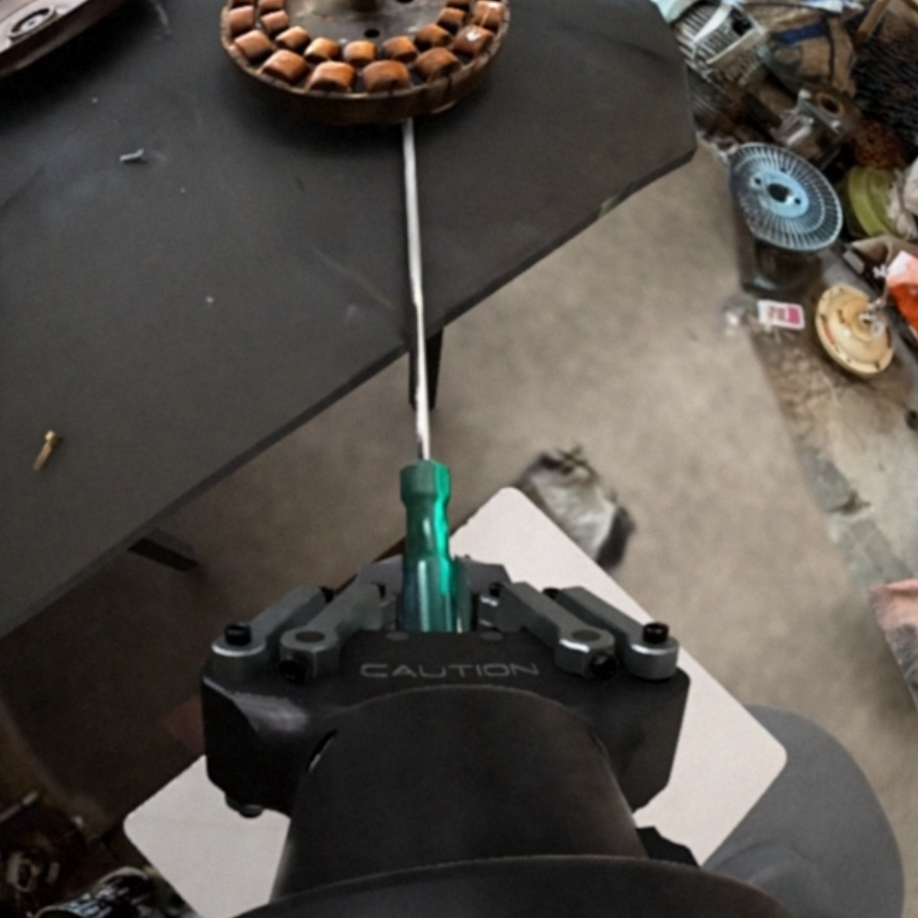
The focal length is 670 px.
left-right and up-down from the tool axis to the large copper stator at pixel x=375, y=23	2 centimeters to the left / 24 centimeters up
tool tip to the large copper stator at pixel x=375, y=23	25 centimeters
